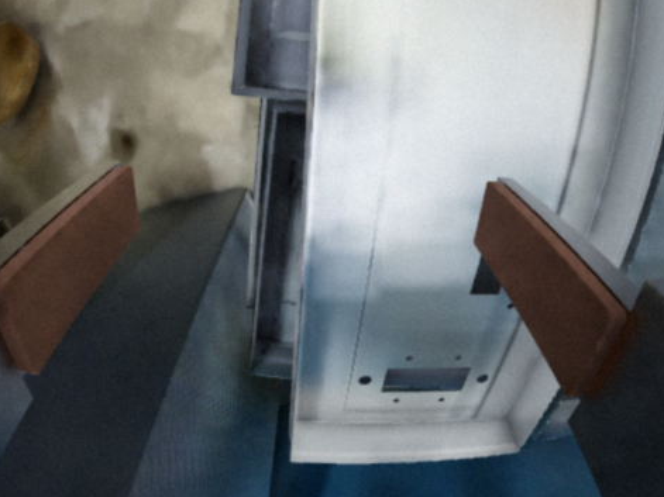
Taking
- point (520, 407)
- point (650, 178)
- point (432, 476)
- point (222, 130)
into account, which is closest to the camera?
point (650, 178)

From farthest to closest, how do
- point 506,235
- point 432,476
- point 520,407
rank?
point 432,476, point 520,407, point 506,235

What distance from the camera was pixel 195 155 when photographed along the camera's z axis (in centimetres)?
35.3

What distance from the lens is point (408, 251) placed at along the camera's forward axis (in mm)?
173

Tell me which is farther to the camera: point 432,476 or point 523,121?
point 432,476

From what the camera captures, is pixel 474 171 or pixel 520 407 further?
pixel 520 407

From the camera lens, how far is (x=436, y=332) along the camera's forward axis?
0.645 ft

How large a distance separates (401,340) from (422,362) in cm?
2.1

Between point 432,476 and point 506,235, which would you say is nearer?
point 506,235

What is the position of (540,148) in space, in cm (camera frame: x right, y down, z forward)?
(8.6, -4.0, 15.3)

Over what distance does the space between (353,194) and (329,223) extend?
1.5cm

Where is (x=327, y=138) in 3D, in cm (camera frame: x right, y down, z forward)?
(-0.1, -4.0, 14.9)

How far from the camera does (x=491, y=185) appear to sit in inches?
3.22

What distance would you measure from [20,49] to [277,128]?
0.271 meters

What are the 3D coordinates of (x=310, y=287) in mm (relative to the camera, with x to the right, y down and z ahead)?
(-9, 17, 181)

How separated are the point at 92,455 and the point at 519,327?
20.4 centimetres

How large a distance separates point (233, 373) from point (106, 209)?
0.196 m

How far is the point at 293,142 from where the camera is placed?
17.8 cm

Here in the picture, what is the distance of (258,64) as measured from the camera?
0.160 m

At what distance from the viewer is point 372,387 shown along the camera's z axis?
0.700 feet

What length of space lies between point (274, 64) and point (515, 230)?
12.9cm

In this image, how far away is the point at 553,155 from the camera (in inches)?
6.09

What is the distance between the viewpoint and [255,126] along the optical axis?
0.344 metres
